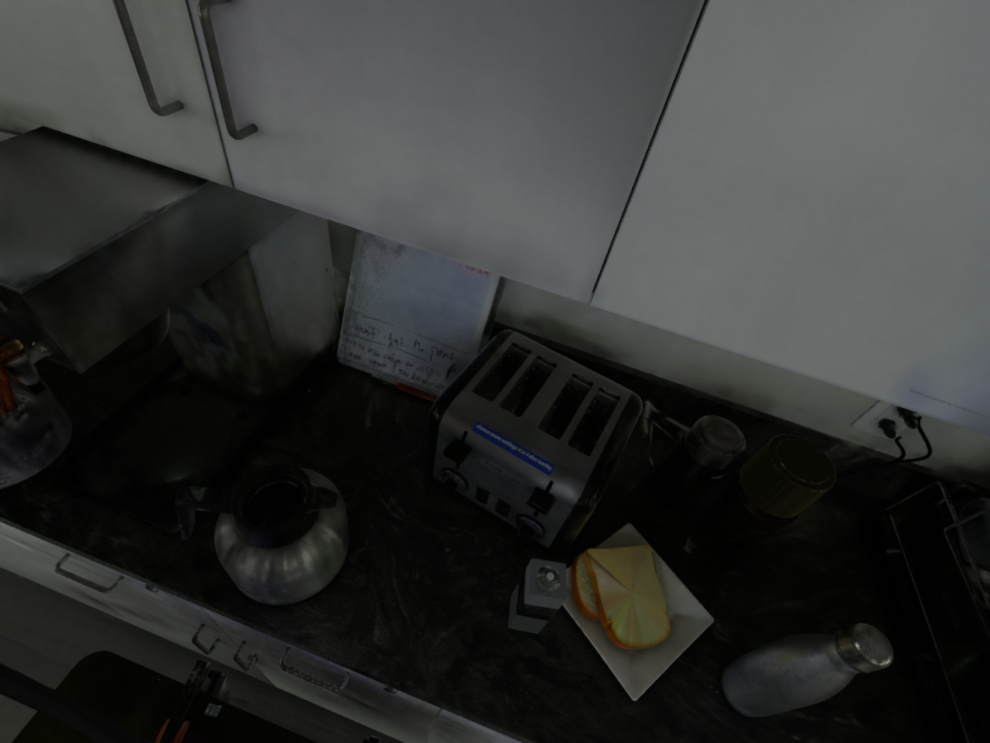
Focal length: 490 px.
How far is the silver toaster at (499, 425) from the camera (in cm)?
70.0
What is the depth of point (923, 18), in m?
0.279
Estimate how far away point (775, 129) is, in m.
0.336
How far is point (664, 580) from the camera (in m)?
0.764
